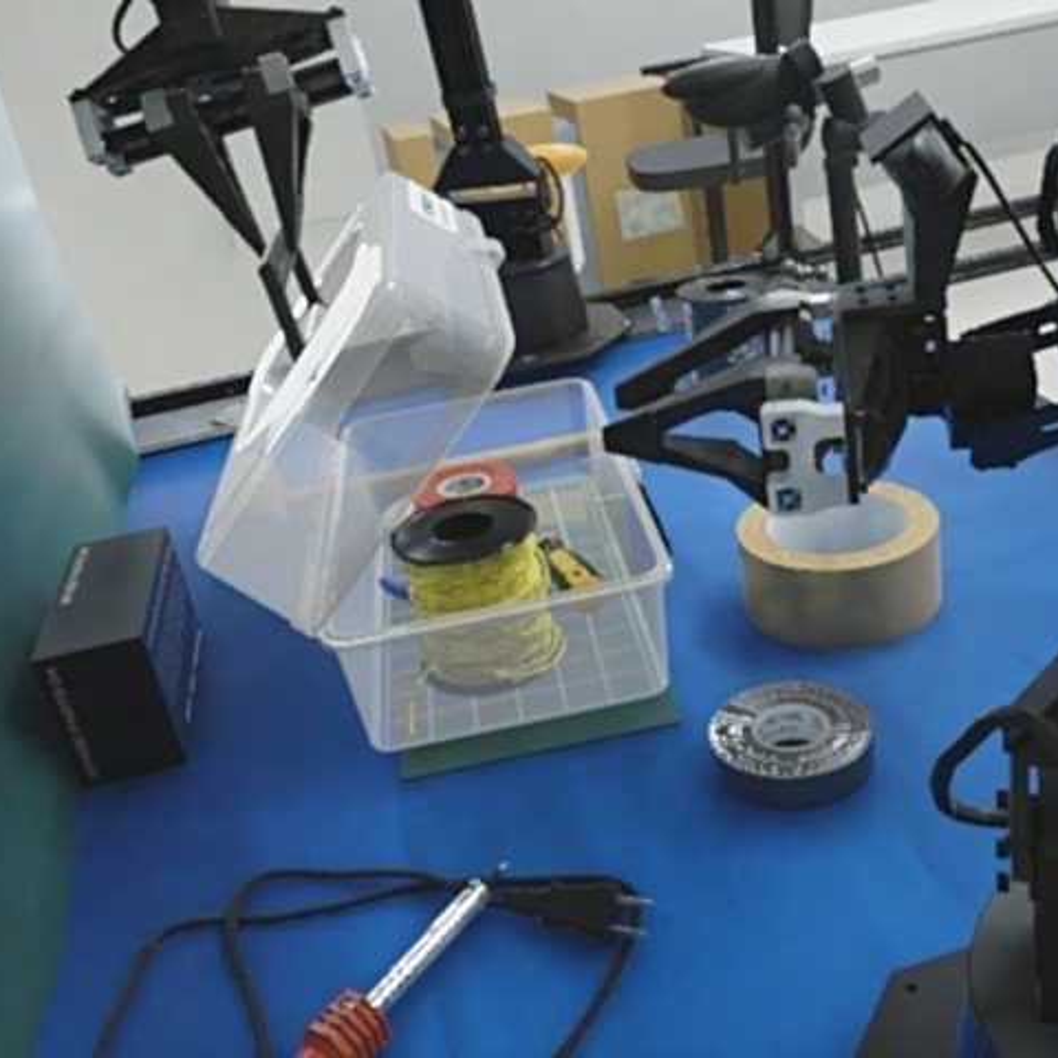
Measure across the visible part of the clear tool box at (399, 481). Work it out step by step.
Physical size ≈ 27.0 cm
Edge pixels: (260, 265), (551, 716)
Size in the image = √((551 − 260)² + (716 − 265)²) = 537 px
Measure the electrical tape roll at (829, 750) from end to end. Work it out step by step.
Physical size ≈ 7.5 cm
Edge pixels: (709, 746), (875, 746)
Size in the image = 875 − 709 = 166 px
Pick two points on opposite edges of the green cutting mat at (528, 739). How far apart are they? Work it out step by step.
Physical size ≈ 14.4 cm
Edge pixels: (401, 773), (673, 701)
Size in the image = √((673 − 401)² + (773 − 701)²) = 281 px
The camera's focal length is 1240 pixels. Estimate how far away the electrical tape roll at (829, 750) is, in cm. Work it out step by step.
Depth = focal length × physical size / size in the image = 1240 × 7.5 / 166 = 56.0 cm
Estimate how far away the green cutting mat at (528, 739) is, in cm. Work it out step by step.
Depth = focal length × physical size / size in the image = 1240 × 14.4 / 281 = 63.5 cm
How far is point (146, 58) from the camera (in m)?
0.628
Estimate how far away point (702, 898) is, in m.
0.516
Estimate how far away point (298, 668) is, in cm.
73.5
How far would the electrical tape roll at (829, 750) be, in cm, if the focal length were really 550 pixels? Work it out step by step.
Depth = focal length × physical size / size in the image = 550 × 7.5 / 166 = 24.8 cm
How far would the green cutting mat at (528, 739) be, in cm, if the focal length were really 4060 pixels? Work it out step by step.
Depth = focal length × physical size / size in the image = 4060 × 14.4 / 281 = 208.1 cm
